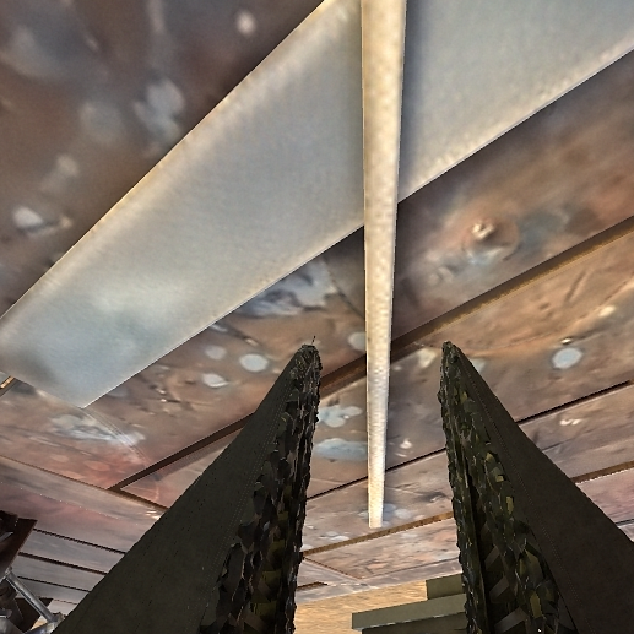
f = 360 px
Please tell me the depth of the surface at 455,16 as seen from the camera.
5.3 centimeters
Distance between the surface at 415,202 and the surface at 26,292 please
11.9 centimeters
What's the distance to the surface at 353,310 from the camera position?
11.7 centimeters
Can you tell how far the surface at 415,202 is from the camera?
8.6 centimeters
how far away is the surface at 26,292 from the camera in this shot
12.4 centimeters
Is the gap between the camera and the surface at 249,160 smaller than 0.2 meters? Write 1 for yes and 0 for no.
1
